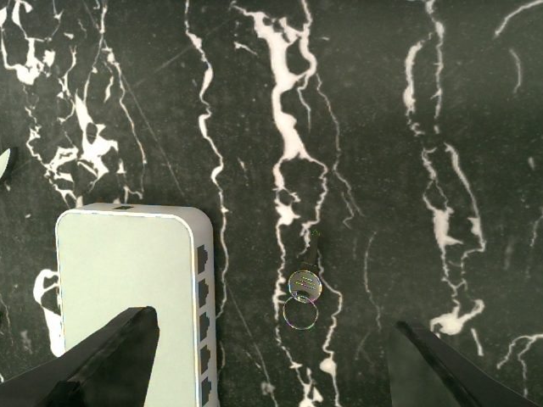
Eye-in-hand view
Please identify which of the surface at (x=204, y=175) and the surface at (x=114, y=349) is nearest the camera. The surface at (x=114, y=349)
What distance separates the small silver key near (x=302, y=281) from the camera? 10.8in
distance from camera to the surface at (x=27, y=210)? 12.5in
